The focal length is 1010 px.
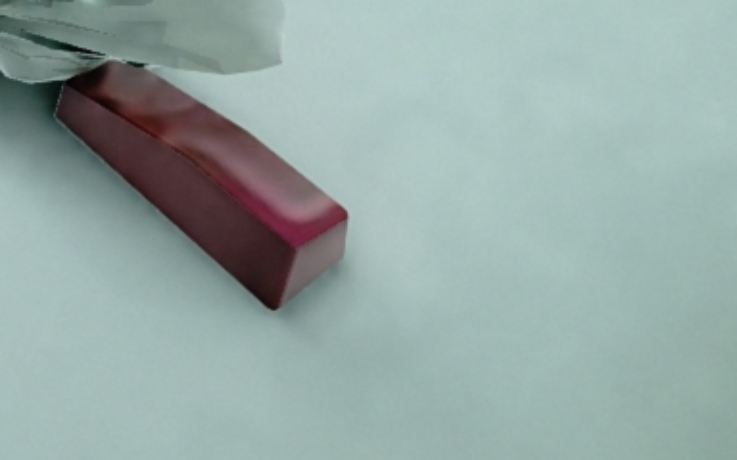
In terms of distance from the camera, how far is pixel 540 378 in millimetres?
473

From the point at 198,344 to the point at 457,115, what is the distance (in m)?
0.194

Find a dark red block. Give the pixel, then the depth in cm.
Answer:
(248, 181), 45.5 cm

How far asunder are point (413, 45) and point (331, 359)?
20.5 cm

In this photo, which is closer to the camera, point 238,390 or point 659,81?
point 238,390

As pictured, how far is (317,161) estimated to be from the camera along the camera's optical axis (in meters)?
0.525

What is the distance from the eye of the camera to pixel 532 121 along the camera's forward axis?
1.827ft

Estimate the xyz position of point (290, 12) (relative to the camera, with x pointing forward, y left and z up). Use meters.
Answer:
(0.581, 0.045, 0.126)

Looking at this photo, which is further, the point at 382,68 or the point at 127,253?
the point at 382,68

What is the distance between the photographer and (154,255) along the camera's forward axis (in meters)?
0.483

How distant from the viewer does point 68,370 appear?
44.6 centimetres

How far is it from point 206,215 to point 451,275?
123 millimetres

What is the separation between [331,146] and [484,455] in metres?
0.179

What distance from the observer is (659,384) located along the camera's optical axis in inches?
18.84

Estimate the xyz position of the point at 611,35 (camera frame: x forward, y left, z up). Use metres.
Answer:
(0.601, -0.144, 0.116)

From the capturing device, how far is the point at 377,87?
21.94 inches

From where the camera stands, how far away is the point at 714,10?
623mm

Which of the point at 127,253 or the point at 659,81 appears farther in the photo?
the point at 659,81
